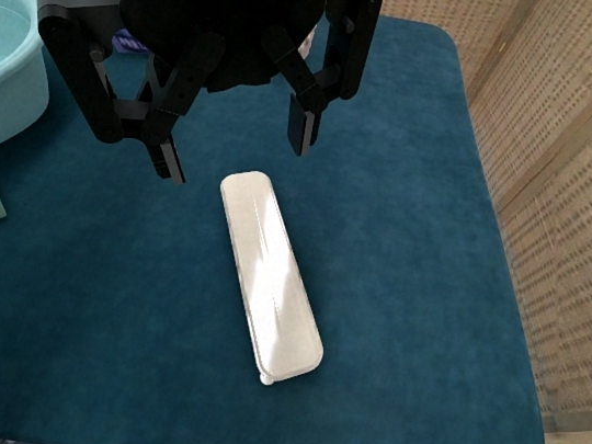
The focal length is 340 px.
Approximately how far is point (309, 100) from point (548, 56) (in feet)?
3.032

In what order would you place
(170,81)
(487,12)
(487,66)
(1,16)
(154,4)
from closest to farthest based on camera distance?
(154,4) → (170,81) → (1,16) → (487,12) → (487,66)

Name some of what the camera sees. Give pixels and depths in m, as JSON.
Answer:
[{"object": "beige long case", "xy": [250, 208], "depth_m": 0.336}]

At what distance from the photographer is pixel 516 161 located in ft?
2.855

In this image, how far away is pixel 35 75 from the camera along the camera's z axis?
0.368m

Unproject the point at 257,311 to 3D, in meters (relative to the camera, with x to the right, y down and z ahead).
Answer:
(-0.031, 0.073, 0.282)

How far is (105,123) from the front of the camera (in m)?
0.155

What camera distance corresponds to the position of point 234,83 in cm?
16.4

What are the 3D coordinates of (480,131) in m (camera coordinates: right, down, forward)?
(0.605, -0.297, 1.074)

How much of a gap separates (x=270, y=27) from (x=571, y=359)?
2.920 ft

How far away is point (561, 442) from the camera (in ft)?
2.343

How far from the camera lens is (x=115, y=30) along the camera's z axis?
0.132 meters

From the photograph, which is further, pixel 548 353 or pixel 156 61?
pixel 548 353

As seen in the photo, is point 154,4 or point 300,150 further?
point 300,150

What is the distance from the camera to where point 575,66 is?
70.5cm

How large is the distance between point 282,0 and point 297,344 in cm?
22.9

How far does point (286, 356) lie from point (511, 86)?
1037 millimetres

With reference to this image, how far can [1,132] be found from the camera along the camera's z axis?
36.3cm
